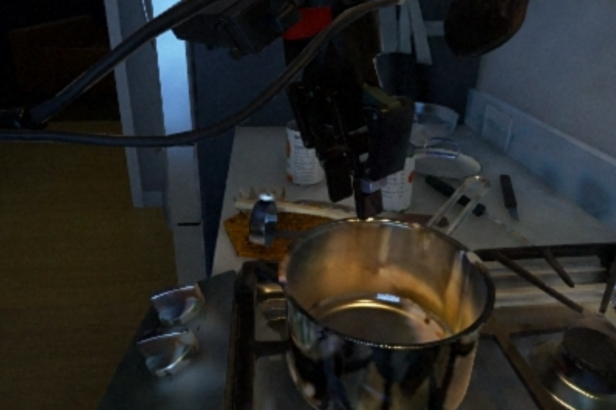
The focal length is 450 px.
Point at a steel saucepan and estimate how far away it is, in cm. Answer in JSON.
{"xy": [426, 307], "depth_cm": 45.5}
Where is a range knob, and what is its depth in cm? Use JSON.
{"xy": [157, 351], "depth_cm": 44.4}
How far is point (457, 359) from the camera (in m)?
0.320
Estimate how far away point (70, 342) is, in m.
1.674
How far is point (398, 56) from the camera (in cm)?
115.6
